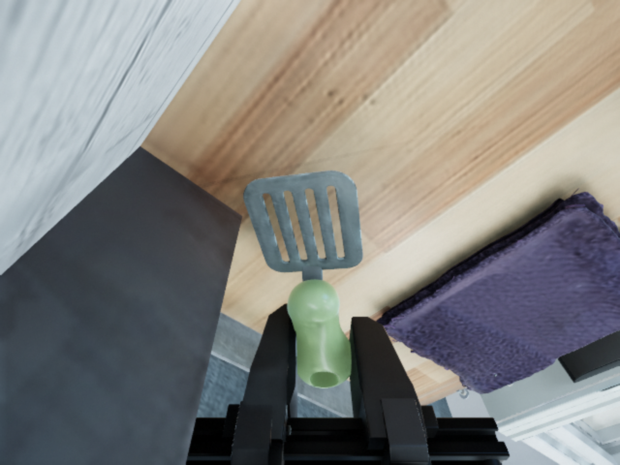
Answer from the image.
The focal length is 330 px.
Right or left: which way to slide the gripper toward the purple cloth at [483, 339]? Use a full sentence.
Relative to my fingers, the purple cloth at [483, 339] is on my right.
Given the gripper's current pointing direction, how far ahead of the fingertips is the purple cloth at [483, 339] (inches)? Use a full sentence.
Moving straight along its axis, the tool tip reaches the level of the purple cloth at [483, 339] after 0.9 in.
